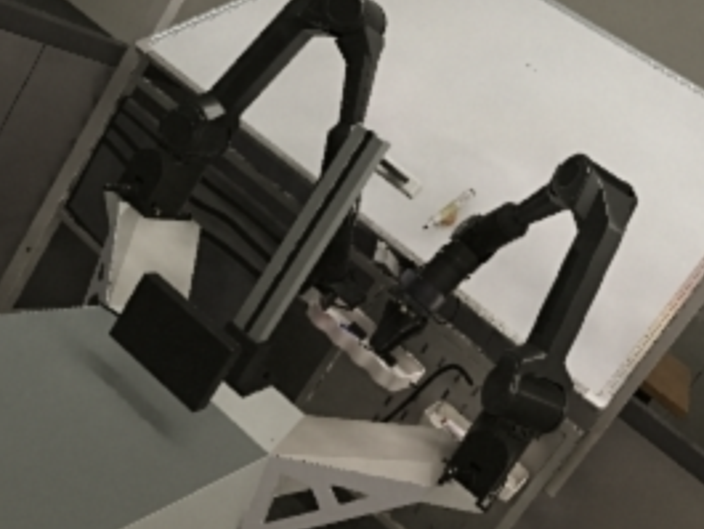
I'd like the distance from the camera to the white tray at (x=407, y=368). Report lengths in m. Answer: 1.10 m, roughly.
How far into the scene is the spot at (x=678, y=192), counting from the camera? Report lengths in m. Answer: Somewhere near 1.35 m.
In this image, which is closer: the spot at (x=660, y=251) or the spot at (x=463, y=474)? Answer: The spot at (x=463, y=474) is in front.
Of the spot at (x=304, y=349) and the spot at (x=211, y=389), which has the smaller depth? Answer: The spot at (x=211, y=389), by the look of it.
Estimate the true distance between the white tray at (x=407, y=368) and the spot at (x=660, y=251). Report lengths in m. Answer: Best guess: 0.55 m.
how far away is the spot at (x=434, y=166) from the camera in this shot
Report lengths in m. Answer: That's 1.35 m.
